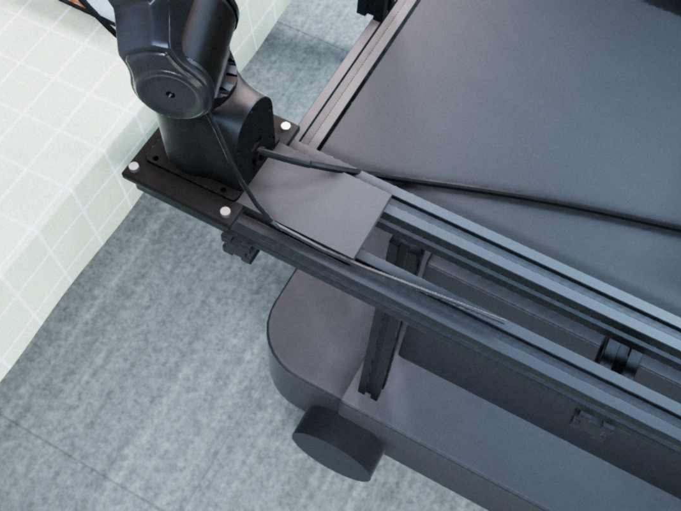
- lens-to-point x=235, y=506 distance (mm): 1303
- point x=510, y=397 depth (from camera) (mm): 1099
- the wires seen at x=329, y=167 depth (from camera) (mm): 710
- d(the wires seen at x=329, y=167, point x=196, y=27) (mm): 175
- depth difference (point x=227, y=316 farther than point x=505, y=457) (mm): 349
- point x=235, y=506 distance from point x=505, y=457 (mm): 453
